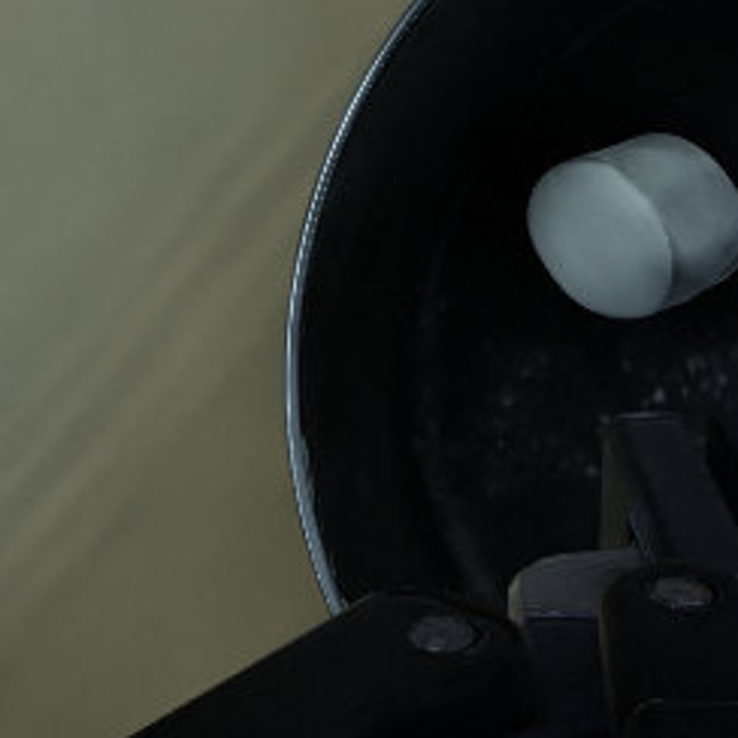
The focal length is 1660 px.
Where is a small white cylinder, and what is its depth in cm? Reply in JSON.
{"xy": [679, 204], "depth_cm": 26.4}
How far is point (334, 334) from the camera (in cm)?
24.6
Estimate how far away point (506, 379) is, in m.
0.30
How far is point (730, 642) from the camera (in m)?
0.11
